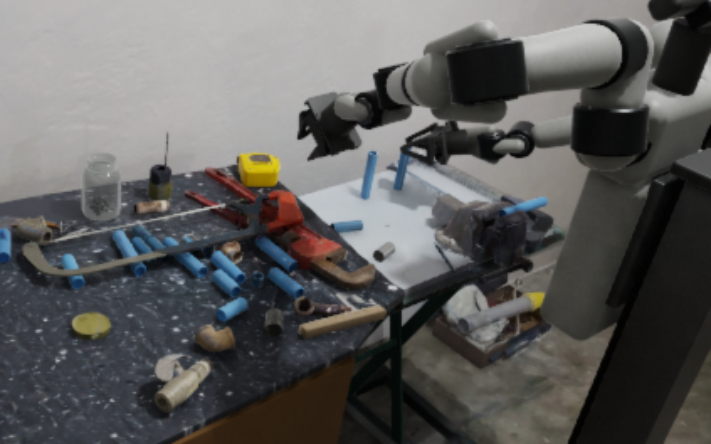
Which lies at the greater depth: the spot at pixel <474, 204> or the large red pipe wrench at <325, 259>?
The spot at pixel <474, 204>
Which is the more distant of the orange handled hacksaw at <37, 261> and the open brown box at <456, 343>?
The open brown box
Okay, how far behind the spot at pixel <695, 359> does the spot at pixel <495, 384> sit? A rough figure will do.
1.4m
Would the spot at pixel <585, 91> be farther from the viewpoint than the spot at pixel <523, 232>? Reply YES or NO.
NO
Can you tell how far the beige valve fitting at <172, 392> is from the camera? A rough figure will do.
1.1m
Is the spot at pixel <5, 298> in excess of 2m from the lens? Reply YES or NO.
NO
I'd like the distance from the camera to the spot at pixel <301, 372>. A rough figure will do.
1.2m
